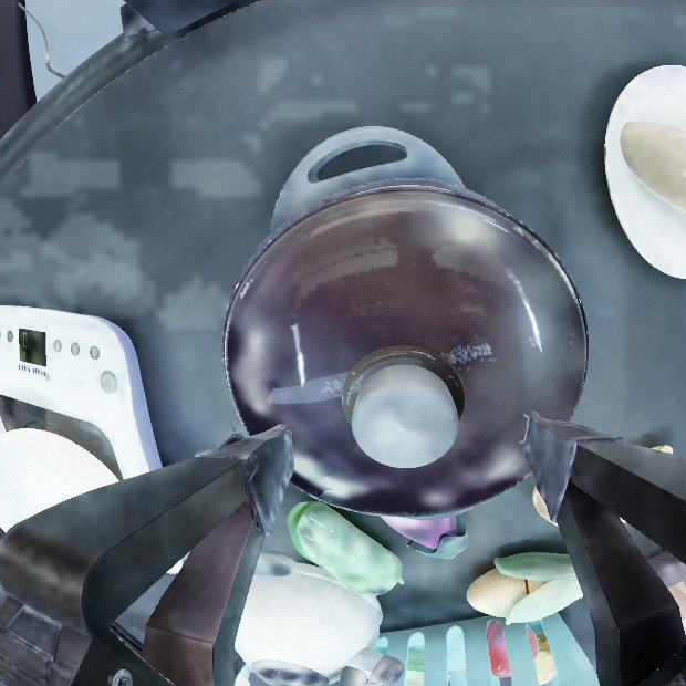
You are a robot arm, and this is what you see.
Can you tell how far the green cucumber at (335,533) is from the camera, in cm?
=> 19.2 cm.
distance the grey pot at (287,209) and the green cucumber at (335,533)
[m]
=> roughly 0.161 m
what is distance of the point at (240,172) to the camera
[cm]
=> Around 15.6 cm.
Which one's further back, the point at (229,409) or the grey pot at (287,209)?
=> The point at (229,409) is the more distant one.
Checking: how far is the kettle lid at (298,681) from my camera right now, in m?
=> Somewhere near 0.196 m.
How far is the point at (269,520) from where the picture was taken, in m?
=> The depth is 0.089 m.
